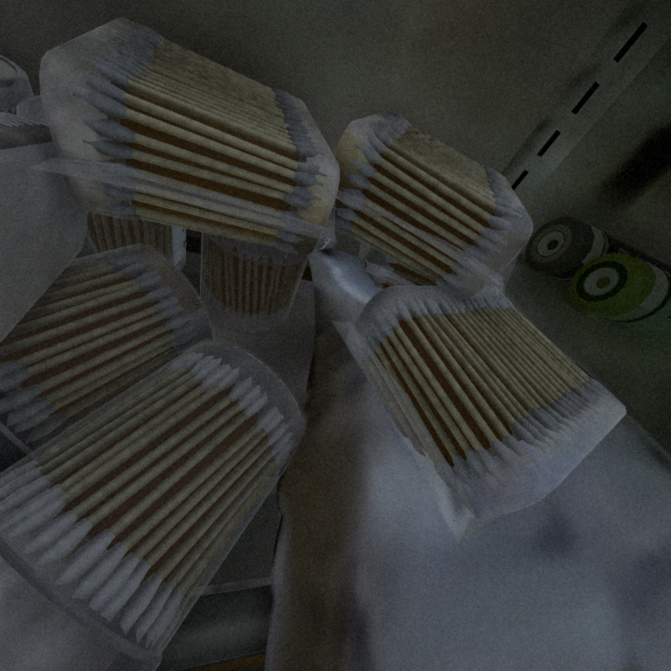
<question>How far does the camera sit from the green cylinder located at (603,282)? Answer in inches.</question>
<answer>7.8 inches.</answer>
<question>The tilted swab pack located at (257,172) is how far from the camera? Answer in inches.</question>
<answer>3.4 inches.</answer>
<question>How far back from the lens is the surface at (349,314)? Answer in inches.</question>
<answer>5.3 inches.</answer>
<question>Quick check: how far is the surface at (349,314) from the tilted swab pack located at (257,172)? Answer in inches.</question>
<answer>2.8 inches.</answer>
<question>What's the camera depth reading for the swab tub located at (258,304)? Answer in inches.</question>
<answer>5.9 inches.</answer>
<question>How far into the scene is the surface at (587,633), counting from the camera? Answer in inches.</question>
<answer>2.5 inches.</answer>
